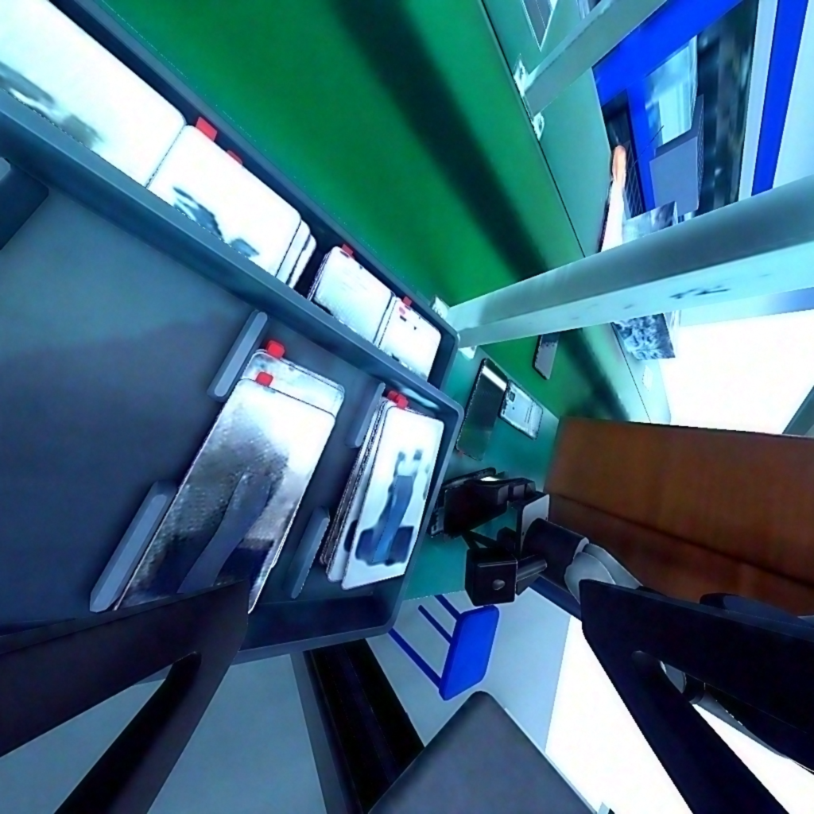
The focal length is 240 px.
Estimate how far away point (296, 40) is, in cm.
21.0
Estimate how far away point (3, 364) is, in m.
0.113
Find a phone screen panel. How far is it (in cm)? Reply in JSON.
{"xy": [241, 489], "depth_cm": 16.4}
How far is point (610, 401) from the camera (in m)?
0.891
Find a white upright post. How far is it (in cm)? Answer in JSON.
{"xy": [672, 267], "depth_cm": 16.1}
